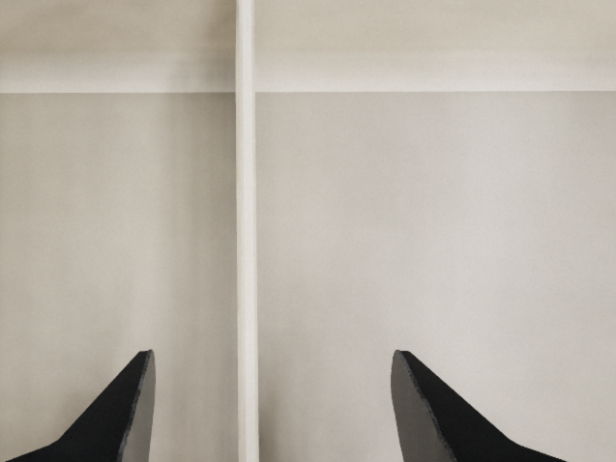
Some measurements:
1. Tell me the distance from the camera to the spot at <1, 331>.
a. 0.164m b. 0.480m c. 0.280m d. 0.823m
a. 0.164m
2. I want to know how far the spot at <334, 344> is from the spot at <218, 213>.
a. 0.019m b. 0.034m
b. 0.034m
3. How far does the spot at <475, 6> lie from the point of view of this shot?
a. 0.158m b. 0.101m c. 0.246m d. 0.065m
a. 0.158m
